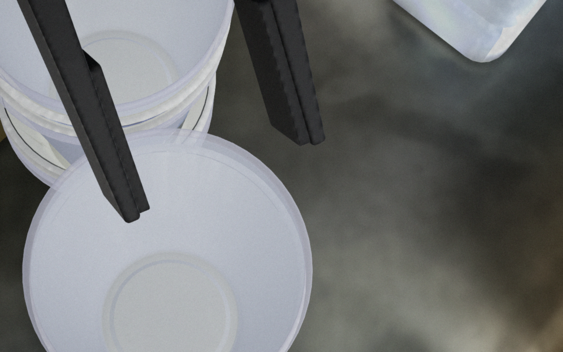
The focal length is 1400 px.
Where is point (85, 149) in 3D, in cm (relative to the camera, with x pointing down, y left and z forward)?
(-0.7, 5.1, 36.4)

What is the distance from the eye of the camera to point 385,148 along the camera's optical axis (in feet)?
2.469

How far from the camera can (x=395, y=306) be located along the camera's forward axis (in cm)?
73.4

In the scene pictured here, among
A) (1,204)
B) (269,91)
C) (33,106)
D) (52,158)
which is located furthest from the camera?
(1,204)

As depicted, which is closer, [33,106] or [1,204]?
[33,106]

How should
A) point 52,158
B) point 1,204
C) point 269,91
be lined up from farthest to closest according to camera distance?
point 1,204 > point 52,158 > point 269,91

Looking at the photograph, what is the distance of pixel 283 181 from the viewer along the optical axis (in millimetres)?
744

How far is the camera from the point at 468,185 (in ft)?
2.465

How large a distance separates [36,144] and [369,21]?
242 millimetres

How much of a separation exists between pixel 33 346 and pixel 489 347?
0.775ft

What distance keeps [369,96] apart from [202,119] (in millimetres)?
206

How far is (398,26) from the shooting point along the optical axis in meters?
0.768

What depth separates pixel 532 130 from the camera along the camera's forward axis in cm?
76.1

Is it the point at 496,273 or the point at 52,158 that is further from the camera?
the point at 496,273

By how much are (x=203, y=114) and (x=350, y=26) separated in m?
0.215

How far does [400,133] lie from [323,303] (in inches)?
4.02

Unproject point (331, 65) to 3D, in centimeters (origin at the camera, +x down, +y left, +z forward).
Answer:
(-6.0, -2.7, 76.0)

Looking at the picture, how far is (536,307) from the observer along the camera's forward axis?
73.9cm

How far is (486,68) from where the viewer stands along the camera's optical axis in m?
0.767

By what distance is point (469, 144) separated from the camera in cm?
75.6

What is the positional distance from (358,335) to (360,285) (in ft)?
0.087

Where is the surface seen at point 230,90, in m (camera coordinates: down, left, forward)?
(-0.046, 0.027, 0.753)
